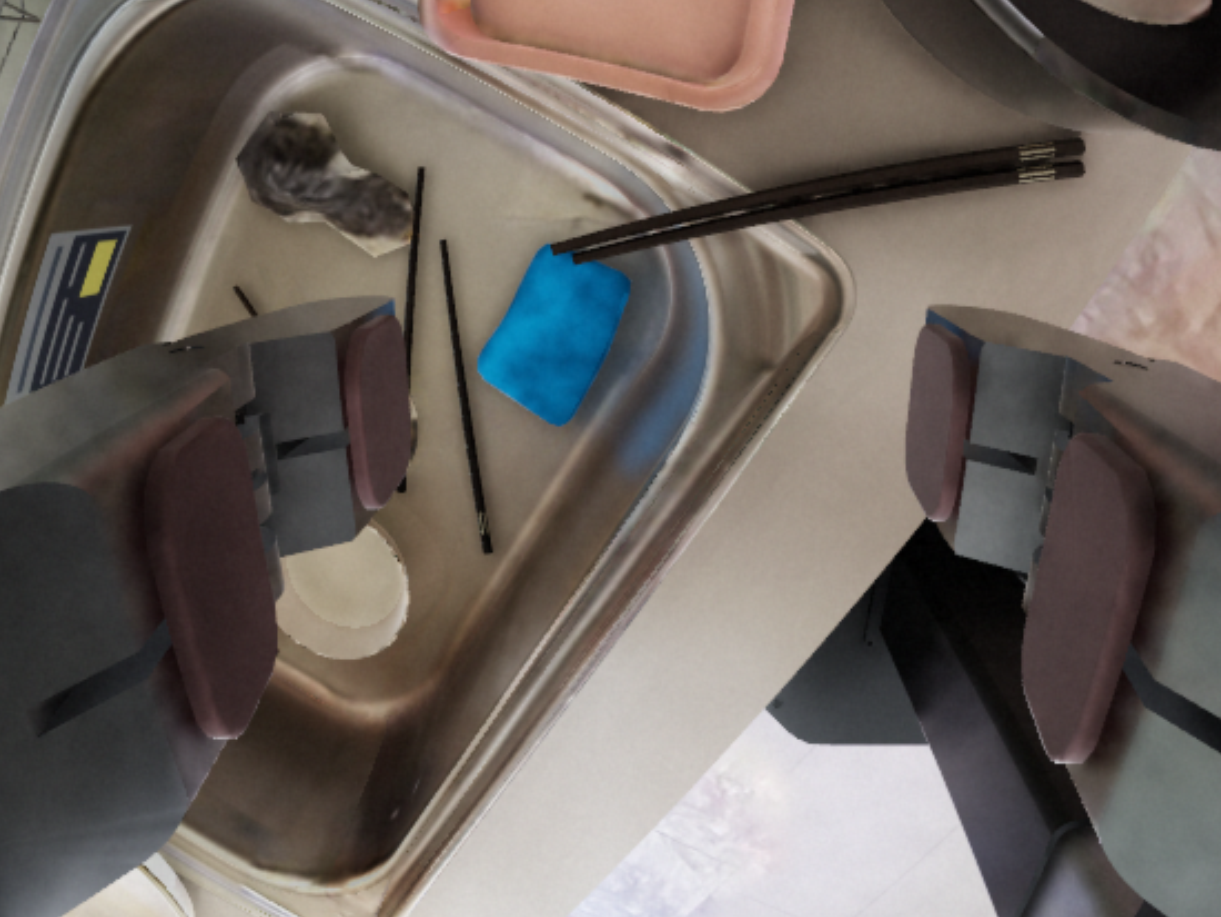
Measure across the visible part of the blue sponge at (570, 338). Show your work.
True size: about 7.3 cm
Opposite edges: (510, 305), (605, 358)
Size in pixels = sqrt((605 - 510)^2 + (358 - 305)^2) = 109 px
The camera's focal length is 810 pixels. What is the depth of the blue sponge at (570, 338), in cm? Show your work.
Depth = focal length * true size / size in pixels = 810 * 7.3 / 109 = 54.2 cm
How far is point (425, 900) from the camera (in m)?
0.491
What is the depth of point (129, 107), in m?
0.353
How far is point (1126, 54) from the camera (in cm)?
28.1
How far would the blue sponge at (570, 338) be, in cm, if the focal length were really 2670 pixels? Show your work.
Depth = focal length * true size / size in pixels = 2670 * 7.3 / 109 = 178.8 cm
